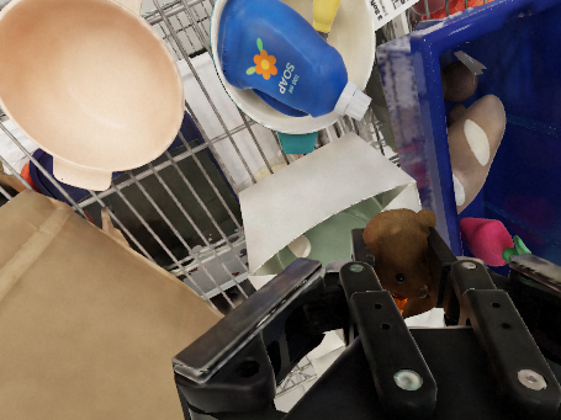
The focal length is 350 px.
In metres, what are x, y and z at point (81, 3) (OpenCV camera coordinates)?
(-0.134, -0.141, 0.284)

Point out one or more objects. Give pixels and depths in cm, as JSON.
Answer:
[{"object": "pink bowl", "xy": [115, 85], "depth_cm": 32.6}, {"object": "blue toy bottle", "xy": [287, 59], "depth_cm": 26.9}, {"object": "white cardboard box", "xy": [305, 186], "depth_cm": 31.6}]

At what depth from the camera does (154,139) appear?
329mm

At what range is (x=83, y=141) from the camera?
0.323 meters

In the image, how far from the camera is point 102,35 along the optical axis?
0.310 m

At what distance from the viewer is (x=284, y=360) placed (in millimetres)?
109

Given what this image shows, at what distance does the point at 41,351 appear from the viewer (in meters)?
0.257

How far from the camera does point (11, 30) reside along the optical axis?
10.83 inches

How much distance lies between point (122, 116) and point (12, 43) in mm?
79

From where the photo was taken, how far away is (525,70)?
11.52 inches

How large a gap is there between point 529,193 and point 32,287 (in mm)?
449

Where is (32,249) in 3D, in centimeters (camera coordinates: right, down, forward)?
(-18.4, 3.3, 29.5)

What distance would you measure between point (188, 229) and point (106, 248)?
1.421 feet

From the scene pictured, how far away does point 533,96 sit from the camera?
294mm

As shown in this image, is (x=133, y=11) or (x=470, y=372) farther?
(x=133, y=11)

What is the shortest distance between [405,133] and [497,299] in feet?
0.875

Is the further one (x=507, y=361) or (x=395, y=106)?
(x=395, y=106)

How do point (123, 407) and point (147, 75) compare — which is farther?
point (147, 75)
